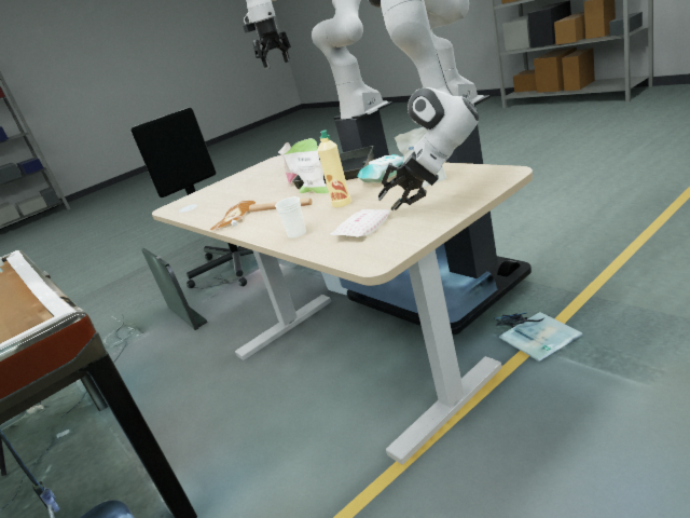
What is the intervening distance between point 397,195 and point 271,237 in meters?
0.409

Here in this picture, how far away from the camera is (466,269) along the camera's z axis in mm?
2089

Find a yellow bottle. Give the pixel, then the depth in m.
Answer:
(342, 192), 1.642 m

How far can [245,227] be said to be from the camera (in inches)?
67.79

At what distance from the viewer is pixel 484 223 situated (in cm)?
203.3

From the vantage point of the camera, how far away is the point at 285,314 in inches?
98.14

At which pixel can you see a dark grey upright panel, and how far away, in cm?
(166,277), 271.7 cm

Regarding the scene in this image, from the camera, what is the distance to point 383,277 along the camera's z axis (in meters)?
1.192

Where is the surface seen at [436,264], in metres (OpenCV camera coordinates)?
(0.274, 0.018, 1.571)

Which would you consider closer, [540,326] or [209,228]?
[209,228]

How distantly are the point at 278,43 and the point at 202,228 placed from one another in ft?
2.431

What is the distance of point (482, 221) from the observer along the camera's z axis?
2.021 metres

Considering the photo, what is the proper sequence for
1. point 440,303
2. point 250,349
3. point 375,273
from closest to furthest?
point 375,273
point 440,303
point 250,349

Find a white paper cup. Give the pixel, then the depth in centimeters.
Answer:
[292, 214], 149.0 centimeters

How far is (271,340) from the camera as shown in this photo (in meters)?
2.455

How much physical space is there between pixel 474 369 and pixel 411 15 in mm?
1202

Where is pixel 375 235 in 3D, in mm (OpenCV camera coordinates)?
(82, -62, 1388)

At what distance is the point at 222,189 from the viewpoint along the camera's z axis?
2.242m

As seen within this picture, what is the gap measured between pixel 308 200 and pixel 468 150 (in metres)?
0.619

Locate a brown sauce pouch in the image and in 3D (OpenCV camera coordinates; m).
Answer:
(238,213), at (-0.372, -0.161, 1.831)

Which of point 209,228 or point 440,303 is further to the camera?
point 209,228
